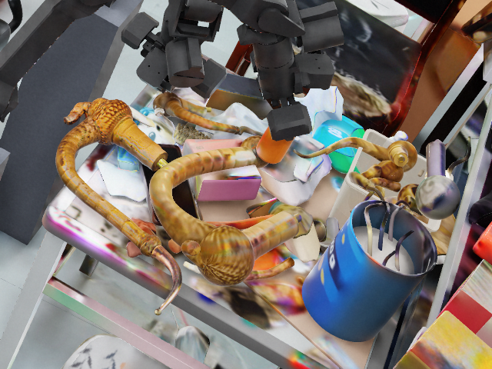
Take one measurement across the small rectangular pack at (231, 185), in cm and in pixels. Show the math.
Physical size ~ 11.4 cm
Edges: (192, 192), (261, 180)
Size in pixels = sqrt((261 - 192)**2 + (192 - 180)**2) = 70 px
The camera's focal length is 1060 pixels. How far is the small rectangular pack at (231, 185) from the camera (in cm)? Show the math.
Distance = focal length * physical size / size in pixels = 1060 * 11.4 / 70 = 172.6 cm
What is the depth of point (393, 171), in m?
1.81
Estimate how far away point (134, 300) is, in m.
2.43
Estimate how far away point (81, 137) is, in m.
1.69
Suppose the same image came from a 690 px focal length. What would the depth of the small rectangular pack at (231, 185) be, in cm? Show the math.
Distance = focal length * physical size / size in pixels = 690 * 11.4 / 70 = 112.4 cm
